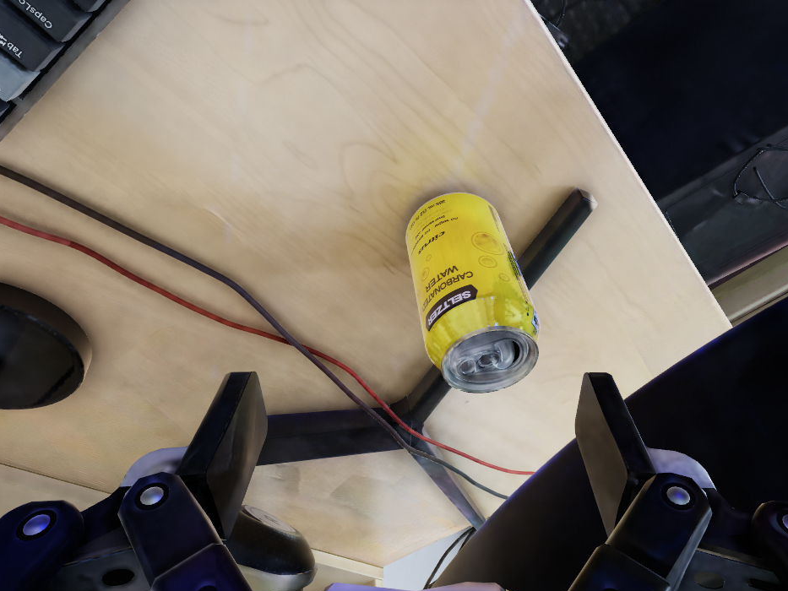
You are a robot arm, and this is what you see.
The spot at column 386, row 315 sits 273 mm from the gripper's fingertips.
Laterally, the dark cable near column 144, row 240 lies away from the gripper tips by 180 mm to the left.
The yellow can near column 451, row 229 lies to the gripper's right.
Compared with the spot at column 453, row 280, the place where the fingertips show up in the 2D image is lower.
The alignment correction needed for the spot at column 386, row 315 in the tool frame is 32 mm to the left and 123 mm down.
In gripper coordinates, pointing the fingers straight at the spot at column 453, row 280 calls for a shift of 15 mm to the right and 38 mm down.
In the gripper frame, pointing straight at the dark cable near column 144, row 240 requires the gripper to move down.
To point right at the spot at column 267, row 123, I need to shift 90 mm to the left and 32 mm up.
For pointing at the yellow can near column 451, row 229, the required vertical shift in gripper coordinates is down.
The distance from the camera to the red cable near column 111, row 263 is 353 mm.
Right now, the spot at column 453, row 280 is 139 mm from the gripper tips.
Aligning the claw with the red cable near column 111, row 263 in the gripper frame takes 207 mm to the left and 57 mm down.
